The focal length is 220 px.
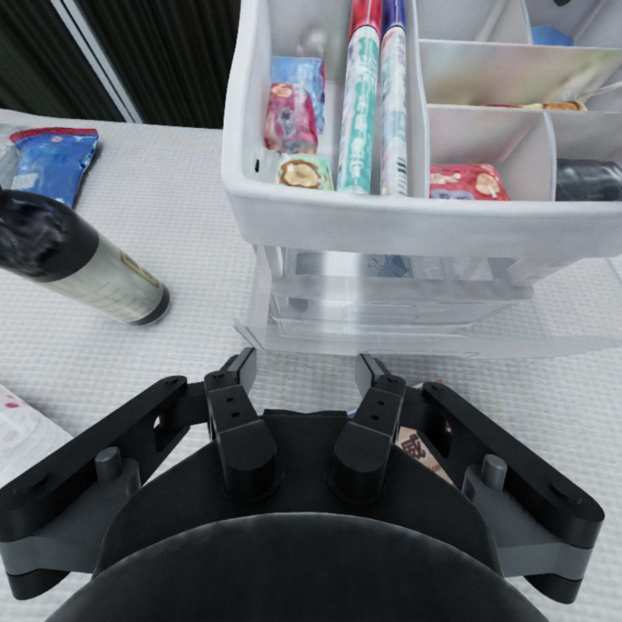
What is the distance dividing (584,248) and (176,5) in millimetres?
927

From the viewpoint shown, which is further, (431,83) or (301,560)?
(431,83)

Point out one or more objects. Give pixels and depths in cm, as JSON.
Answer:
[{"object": "dark bottle", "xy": [83, 266], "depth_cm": 18.6}, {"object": "white marker", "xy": [392, 83], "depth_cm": 11.6}]

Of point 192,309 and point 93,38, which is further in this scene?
point 93,38

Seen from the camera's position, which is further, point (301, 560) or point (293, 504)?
point (293, 504)

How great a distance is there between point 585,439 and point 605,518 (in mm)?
72

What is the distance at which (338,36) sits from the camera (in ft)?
0.482

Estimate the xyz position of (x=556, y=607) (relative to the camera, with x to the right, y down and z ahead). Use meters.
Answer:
(0.223, 0.268, 0.203)

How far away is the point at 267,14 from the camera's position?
13.4 cm

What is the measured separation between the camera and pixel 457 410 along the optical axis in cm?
8.5

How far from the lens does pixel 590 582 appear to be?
0.210 metres

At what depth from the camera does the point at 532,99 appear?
13.7cm

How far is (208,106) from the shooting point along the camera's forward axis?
2.335 feet

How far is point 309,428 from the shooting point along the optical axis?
7.4 centimetres

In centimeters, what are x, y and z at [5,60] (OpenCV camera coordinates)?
(-69.7, -57.1, 51.1)

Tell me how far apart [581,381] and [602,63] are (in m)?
0.324

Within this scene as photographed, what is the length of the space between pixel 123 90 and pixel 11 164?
481 millimetres

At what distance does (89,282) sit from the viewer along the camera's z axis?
0.644 ft
